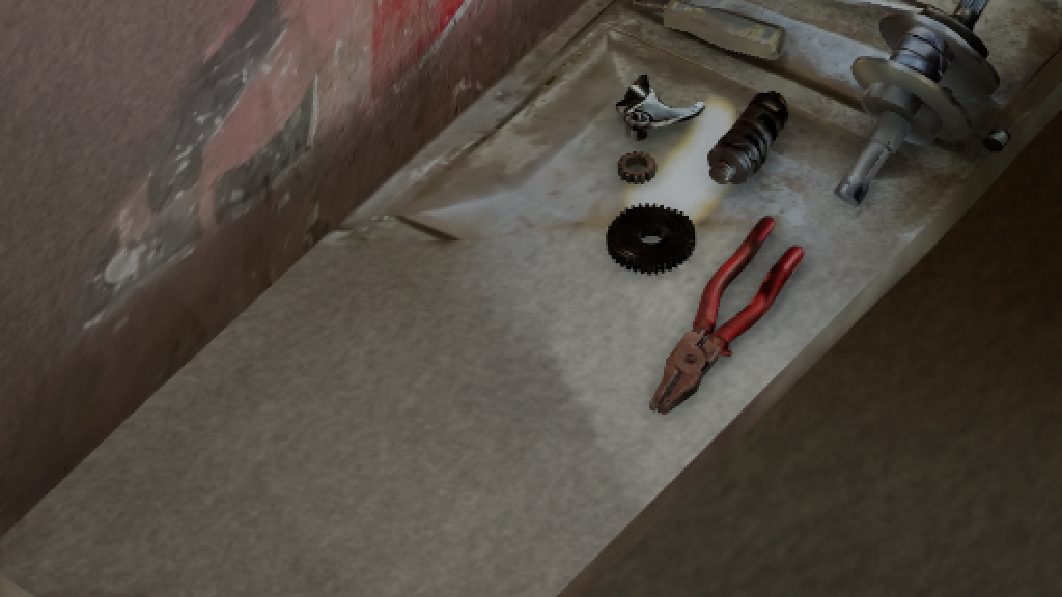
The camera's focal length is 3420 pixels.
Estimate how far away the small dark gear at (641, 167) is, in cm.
298.2
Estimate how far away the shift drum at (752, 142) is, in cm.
296.4
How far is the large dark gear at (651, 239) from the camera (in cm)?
288.2
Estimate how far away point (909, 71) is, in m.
2.906
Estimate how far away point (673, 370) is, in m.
2.785
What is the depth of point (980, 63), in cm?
292.3
